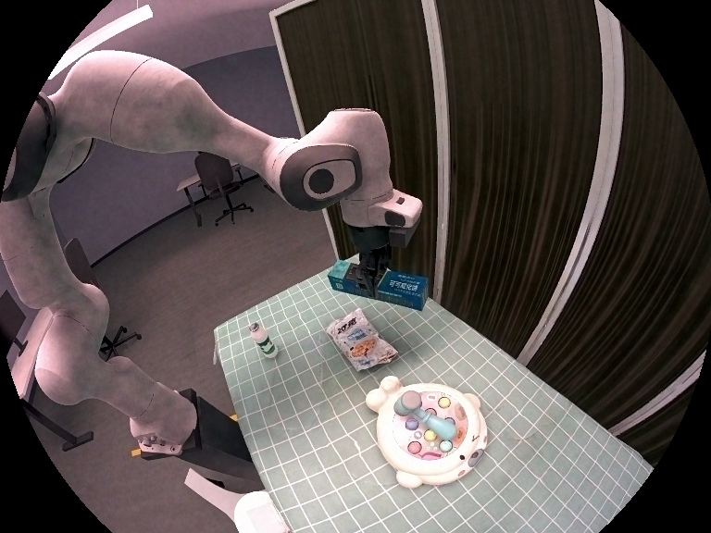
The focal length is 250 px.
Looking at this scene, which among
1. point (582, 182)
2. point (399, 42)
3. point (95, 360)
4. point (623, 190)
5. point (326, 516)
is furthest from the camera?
point (399, 42)

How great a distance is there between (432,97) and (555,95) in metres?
0.369

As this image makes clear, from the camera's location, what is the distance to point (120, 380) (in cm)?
27.2

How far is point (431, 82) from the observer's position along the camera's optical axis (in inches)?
22.99

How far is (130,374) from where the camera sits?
0.305m

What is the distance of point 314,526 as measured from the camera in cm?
26.4

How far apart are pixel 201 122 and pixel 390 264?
38.21 inches

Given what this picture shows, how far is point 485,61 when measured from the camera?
440 millimetres

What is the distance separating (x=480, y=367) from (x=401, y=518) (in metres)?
0.361

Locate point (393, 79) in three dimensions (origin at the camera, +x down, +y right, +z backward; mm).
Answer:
(-588, 120, -620)

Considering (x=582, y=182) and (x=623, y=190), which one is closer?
(x=623, y=190)

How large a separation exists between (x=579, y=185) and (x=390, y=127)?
2.001ft

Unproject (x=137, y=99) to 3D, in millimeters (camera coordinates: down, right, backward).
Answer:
(-161, -211, -134)

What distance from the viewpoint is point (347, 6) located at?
1.579 feet

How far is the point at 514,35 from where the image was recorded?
335mm

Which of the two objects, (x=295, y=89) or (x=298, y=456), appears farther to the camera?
(x=295, y=89)

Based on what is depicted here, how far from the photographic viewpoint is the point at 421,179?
0.812 metres
